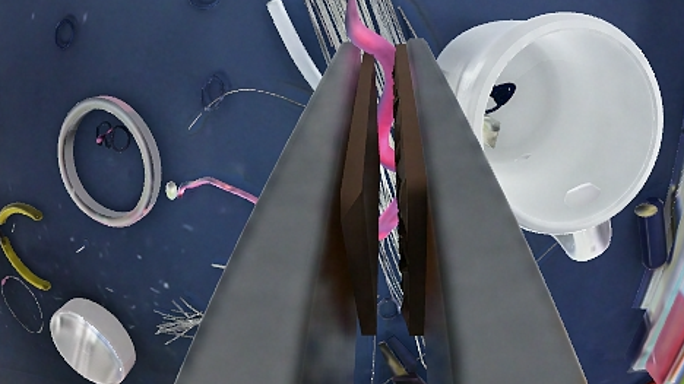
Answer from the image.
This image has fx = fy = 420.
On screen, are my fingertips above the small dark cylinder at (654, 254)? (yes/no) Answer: Yes.
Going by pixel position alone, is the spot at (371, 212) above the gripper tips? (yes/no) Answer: No.
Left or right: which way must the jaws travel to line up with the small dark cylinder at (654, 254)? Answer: With respect to the fingers, the small dark cylinder at (654, 254) is located on the right.
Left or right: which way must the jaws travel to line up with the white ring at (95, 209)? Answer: With respect to the fingers, the white ring at (95, 209) is located on the left.
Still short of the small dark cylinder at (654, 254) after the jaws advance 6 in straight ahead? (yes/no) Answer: No
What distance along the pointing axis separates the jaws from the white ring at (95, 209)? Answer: Only counting the approach direction, the white ring at (95, 209) is forward of the fingertip plane by 11.0 cm.
